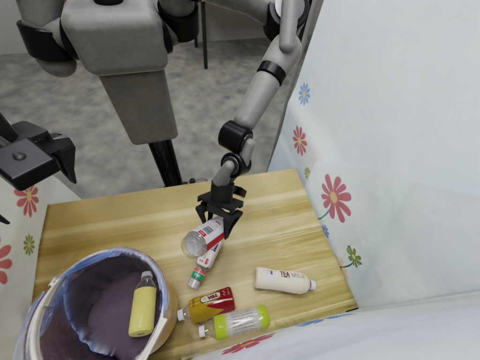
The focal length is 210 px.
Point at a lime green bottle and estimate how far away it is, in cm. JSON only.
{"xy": [233, 327], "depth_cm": 60.9}
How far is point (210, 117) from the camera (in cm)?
225.4
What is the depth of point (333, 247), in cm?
82.1
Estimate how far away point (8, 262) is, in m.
0.576
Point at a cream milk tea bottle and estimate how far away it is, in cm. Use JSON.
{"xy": [281, 281], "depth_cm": 68.9}
